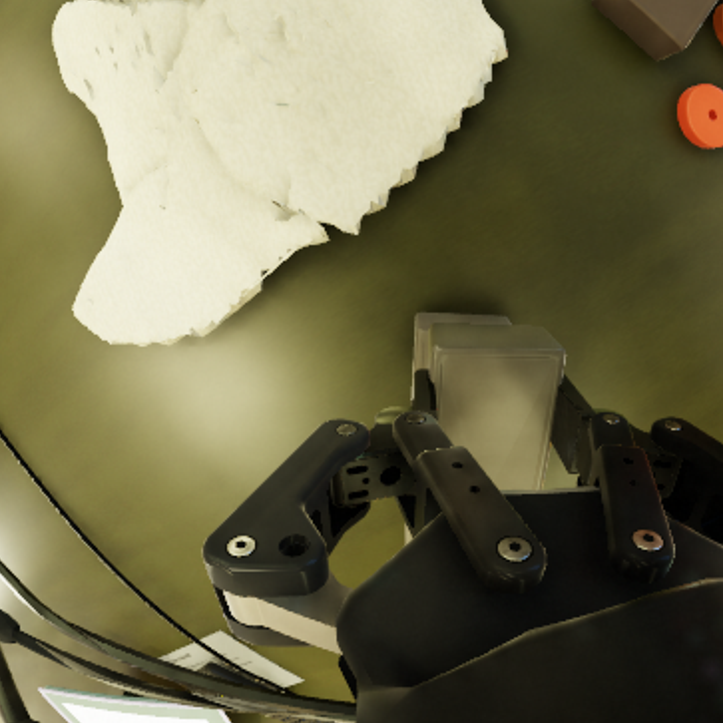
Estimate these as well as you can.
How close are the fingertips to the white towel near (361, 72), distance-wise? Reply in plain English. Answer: Roughly 0.135 m.
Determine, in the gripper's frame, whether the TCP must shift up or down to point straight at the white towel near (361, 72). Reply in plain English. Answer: It's up in the gripper's frame.
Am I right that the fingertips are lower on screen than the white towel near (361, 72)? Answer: Yes.
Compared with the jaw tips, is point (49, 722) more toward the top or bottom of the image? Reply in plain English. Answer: Point (49, 722) is nearer the bottom of the image than the jaw tips.
